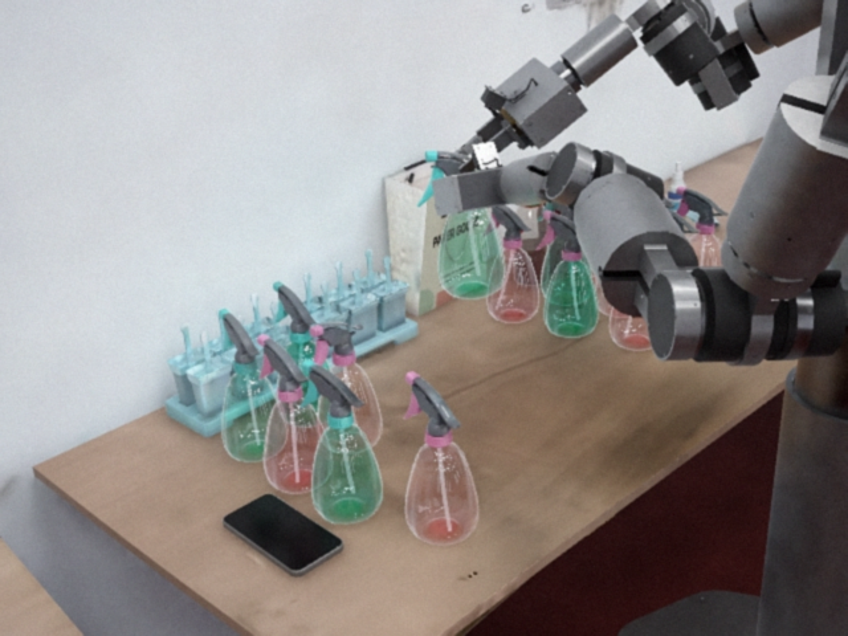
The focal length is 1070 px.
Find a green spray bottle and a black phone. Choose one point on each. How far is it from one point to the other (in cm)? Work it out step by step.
Green spray bottle: at (573, 288), depth ~ 167.7 cm
Black phone: at (294, 535), depth ~ 127.8 cm
Gap in the image plane ~ 49.5 cm
Depth gap = 167.7 - 127.8 = 39.9 cm
Straight-line distance = sqrt(gap in the image plane**2 + depth gap**2) = sqrt(49.5**2 + 39.9**2) = 63.6 cm
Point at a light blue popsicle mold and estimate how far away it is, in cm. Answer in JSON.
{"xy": [400, 331], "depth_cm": 172.2}
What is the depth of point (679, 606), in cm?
169.2
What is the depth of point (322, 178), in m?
1.684
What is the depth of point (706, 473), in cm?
265.1
